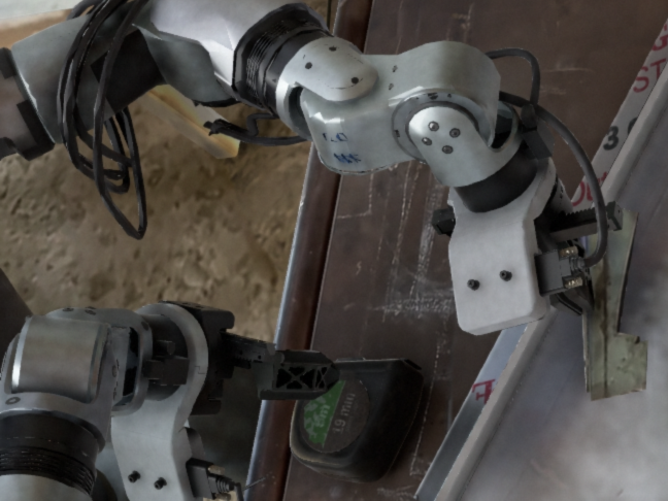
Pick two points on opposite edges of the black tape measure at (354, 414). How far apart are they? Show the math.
Physical span ≈ 7.8 cm
Edge pixels: (338, 479), (368, 359)
Apparent span = √((368 - 338)² + (479 - 359)²) = 124 px
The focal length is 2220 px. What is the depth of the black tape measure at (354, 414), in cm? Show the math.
Depth = focal length · physical span / apparent span = 2220 · 7.8 / 124 = 139.6 cm
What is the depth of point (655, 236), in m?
1.393
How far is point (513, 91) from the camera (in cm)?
149.9
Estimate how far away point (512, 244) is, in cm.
121.3
